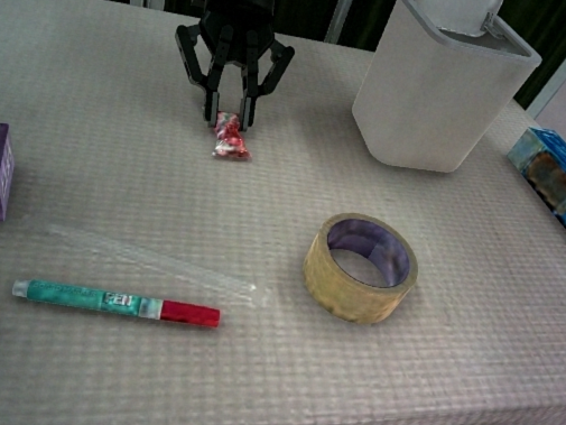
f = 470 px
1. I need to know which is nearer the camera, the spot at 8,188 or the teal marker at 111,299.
The teal marker at 111,299.
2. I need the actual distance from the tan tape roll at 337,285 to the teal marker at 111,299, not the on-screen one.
Approximately 17.4 cm.
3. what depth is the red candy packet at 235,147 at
Approximately 51.4 cm.
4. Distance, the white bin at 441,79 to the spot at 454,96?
Approximately 3.3 cm.
